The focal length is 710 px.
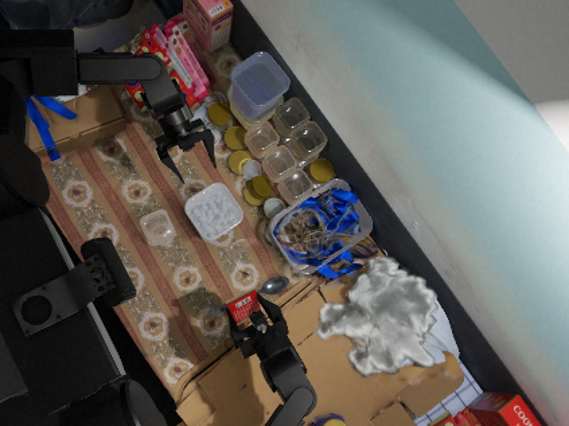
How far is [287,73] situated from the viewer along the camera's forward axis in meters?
1.533

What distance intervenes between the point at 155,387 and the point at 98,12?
1.032m

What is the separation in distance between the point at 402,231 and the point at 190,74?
0.621 meters

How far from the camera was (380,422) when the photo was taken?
1.585 m

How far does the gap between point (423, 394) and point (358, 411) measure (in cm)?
15.0

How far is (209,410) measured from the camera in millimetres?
1555

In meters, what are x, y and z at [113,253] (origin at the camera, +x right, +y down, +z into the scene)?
(-0.229, 0.054, 0.965)

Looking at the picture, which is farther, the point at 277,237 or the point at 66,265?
the point at 277,237

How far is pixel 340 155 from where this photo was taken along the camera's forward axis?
5.071 feet

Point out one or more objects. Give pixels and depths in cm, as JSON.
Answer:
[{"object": "clear jar", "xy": [293, 187], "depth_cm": 160.8}, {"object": "white cotton stuffing", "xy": [396, 312], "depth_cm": 152.9}]

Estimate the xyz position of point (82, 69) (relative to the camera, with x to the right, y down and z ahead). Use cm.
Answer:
(-36.9, -26.3, 131.3)

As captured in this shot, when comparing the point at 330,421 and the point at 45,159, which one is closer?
the point at 330,421

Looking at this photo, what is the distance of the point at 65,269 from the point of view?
38.61 inches

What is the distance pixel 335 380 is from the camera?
5.255ft

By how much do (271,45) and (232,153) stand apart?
0.285 m

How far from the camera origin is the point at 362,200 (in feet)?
5.250

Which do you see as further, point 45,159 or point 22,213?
point 45,159

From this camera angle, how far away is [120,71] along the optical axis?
4.365 ft
